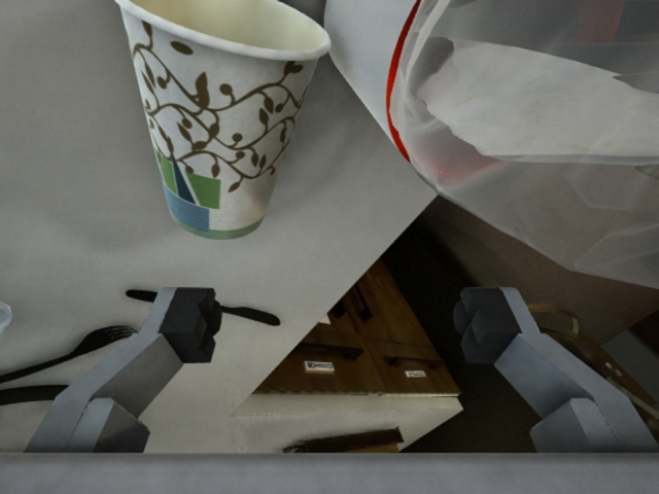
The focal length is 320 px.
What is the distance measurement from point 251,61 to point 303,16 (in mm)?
68

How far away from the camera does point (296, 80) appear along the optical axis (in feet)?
0.439

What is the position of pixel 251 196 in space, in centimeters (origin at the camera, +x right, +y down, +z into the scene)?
(-4.2, -2.7, 17.5)

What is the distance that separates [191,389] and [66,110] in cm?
34.7

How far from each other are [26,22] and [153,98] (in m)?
0.083

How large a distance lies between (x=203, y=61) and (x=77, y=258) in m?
0.203

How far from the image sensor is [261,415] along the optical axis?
1.741 ft

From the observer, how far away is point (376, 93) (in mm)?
123

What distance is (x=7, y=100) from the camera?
0.167 metres

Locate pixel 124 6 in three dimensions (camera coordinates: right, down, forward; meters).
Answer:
(-0.068, -0.079, 0.107)

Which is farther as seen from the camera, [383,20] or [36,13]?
[36,13]

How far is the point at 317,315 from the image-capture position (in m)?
0.386

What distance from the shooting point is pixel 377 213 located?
0.303 metres

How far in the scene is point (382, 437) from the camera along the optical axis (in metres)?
0.768

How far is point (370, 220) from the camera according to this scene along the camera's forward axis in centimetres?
30.7

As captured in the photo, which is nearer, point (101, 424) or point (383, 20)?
point (101, 424)

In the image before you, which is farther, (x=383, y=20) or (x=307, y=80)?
(x=307, y=80)
